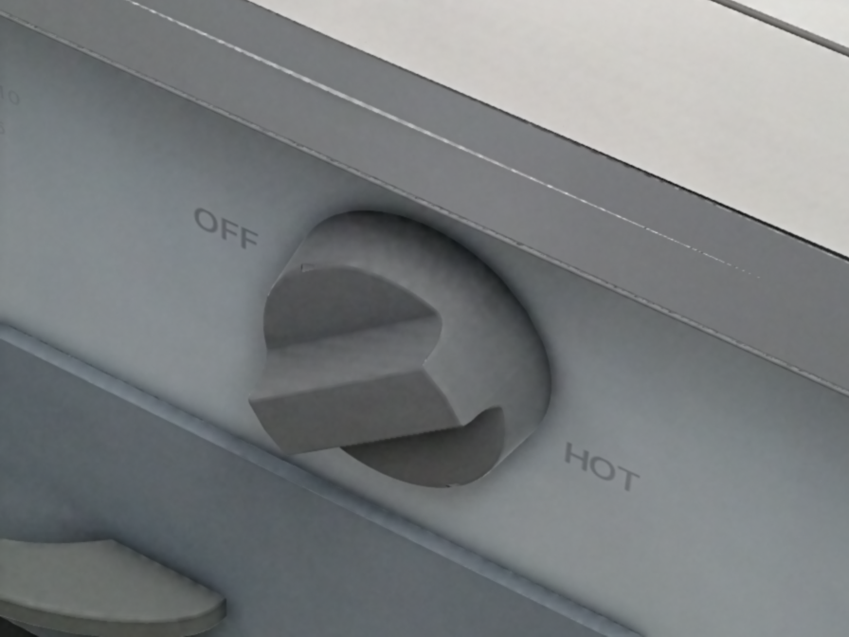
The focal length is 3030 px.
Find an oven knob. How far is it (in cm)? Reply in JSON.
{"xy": [386, 334], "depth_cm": 45.6}
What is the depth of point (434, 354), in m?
0.445
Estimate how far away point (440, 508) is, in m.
0.498
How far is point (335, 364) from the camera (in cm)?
46.1
